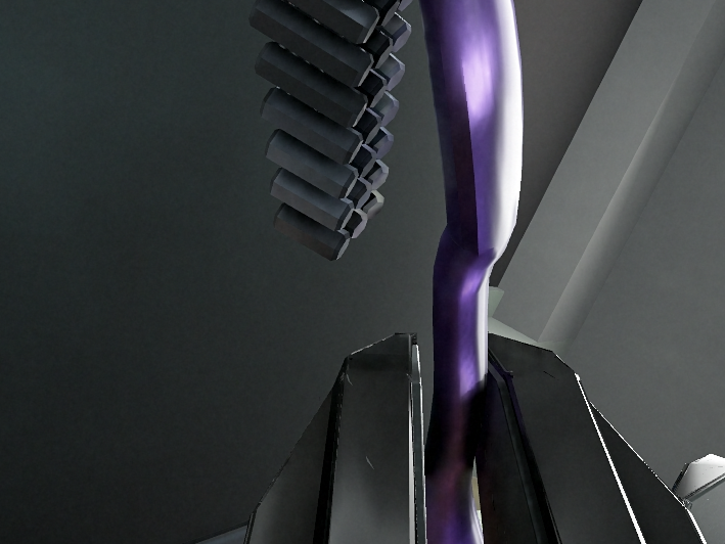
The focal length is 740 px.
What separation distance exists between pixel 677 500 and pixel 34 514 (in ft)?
0.61

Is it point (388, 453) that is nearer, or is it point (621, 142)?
point (388, 453)

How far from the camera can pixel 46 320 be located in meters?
0.20

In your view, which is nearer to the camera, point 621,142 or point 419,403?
point 419,403

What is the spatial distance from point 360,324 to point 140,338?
0.14 meters

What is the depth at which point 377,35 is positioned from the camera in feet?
0.20

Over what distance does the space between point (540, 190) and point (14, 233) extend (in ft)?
6.10

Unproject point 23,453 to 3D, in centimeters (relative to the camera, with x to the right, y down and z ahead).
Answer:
(-9.0, 4.8, 19.7)

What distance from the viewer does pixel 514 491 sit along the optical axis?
0.07m

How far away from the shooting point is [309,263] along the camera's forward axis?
30.9 cm

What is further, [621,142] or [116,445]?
[621,142]

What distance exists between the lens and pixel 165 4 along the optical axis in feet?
0.72

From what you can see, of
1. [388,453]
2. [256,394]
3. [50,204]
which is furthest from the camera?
[256,394]

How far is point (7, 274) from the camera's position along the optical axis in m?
0.18

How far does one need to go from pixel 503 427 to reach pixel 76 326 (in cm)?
16.3

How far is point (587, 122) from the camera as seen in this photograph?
195.5 cm

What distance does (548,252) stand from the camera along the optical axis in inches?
78.02

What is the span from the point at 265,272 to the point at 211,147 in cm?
5.7

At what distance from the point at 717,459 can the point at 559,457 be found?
161mm

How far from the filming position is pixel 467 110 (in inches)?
2.17

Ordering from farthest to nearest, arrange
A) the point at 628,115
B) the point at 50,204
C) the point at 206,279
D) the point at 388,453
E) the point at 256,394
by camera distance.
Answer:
the point at 628,115 > the point at 256,394 > the point at 206,279 > the point at 50,204 > the point at 388,453

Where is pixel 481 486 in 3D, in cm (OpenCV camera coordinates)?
(1.5, 2.7, 9.2)

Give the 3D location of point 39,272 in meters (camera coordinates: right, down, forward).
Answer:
(-0.085, 0.000, 0.193)
